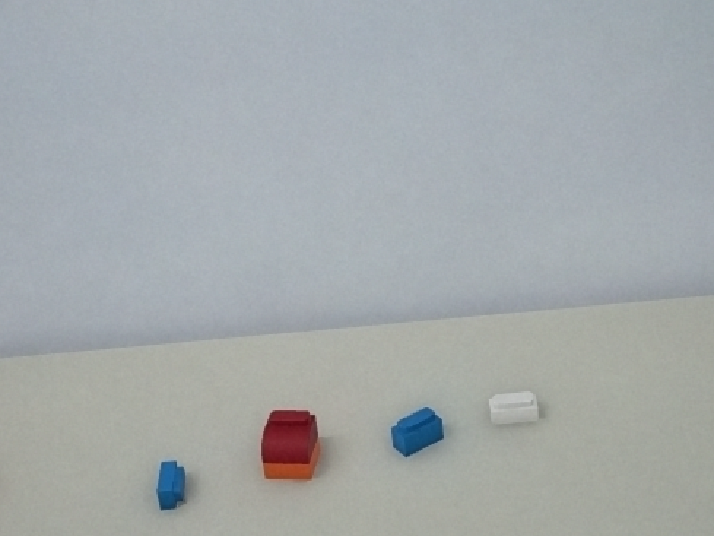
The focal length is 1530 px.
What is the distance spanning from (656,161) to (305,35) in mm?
265

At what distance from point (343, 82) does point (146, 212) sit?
0.176 meters

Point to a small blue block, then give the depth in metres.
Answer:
(167, 489), 0.971 metres

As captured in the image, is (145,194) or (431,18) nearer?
(431,18)

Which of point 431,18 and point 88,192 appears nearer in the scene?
point 431,18

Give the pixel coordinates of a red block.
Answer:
(291, 443)

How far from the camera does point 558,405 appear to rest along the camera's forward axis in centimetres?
103.0

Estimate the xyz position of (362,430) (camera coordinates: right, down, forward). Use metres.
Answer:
(0.004, 0.109, 1.030)

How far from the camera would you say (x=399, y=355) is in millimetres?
1104

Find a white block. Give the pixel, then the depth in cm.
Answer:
(523, 402), 101.3 cm

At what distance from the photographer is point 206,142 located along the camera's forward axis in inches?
42.46

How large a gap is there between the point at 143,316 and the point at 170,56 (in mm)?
211

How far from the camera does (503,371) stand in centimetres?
107.2

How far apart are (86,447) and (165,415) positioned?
0.059 m

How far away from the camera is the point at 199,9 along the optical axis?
1.029 m

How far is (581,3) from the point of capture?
3.355ft

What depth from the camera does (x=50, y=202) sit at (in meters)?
1.104

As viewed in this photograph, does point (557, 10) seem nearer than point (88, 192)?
Yes

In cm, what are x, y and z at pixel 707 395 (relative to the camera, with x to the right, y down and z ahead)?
(23.5, 8.5, 102.2)

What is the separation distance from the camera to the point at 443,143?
1.076 meters
